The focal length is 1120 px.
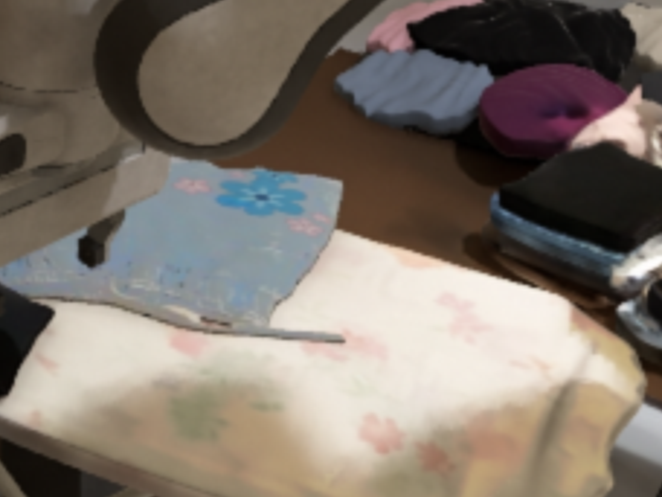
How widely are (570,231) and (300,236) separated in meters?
0.498

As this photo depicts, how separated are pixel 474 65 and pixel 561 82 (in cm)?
17.1

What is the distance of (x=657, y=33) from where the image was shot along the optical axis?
6.085 ft

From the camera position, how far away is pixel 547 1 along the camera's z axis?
1904mm

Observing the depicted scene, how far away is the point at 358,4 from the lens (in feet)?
1.727

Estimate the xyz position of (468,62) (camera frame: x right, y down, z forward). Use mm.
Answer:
(211, -288, 1804)

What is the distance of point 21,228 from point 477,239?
3.094 feet

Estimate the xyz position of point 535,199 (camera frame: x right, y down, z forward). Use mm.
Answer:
(249, -59, 1421)

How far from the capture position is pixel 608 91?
170.0 centimetres

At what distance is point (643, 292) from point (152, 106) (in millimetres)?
965

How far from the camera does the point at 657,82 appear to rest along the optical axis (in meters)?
1.786

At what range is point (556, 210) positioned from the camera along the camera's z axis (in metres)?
1.406

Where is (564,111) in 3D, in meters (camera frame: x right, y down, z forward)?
(0.320, -0.187, 1.613)

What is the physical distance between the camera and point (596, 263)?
1391 millimetres

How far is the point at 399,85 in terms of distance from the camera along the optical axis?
180.2 cm

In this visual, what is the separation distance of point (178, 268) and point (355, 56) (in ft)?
3.536

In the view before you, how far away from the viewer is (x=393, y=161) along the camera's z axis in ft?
5.499
